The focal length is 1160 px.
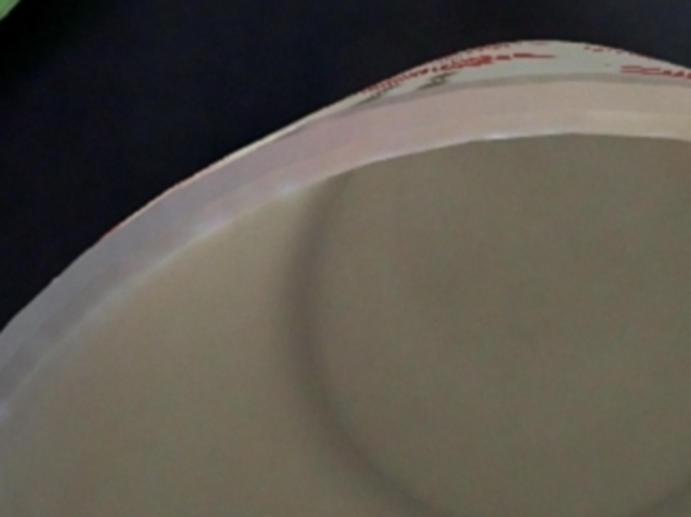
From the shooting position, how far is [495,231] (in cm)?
14.9

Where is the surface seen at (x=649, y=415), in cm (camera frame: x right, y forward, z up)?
(4.0, 15.3, -2.1)

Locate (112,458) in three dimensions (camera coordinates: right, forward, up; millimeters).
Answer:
(-19, 99, -16)

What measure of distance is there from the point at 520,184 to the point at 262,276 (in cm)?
3.5

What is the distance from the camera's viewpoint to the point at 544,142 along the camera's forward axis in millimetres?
145

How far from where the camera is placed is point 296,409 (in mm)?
154

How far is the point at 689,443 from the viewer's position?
153 mm

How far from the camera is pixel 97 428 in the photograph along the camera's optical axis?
0.304 feet

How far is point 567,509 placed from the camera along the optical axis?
0.515 feet

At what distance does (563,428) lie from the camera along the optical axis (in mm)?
154

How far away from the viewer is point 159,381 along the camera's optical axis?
107 millimetres

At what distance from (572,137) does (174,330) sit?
63mm

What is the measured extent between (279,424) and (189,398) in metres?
0.031

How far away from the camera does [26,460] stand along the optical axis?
0.078 m

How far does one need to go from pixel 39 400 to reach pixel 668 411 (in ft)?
0.331

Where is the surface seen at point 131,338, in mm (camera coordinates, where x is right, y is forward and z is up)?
(-16, 90, -6)

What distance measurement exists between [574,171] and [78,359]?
8.6cm
